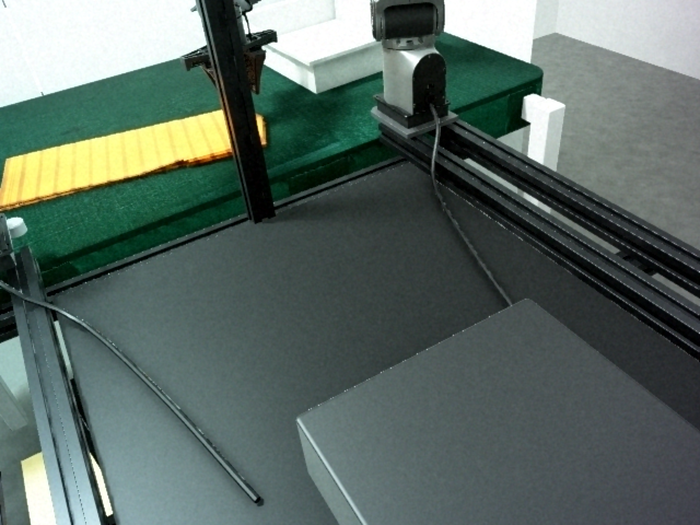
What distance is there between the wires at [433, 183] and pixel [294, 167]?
Approximately 0.227 m
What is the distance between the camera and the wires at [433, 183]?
Approximately 0.804 m
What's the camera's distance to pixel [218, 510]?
Approximately 0.477 m
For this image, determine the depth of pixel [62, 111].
Approximately 1.167 m
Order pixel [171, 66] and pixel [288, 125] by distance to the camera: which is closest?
Pixel [288, 125]
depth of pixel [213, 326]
Approximately 0.640 m
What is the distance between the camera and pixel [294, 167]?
Approximately 0.917 m
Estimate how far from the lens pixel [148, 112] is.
Approximately 1.127 m
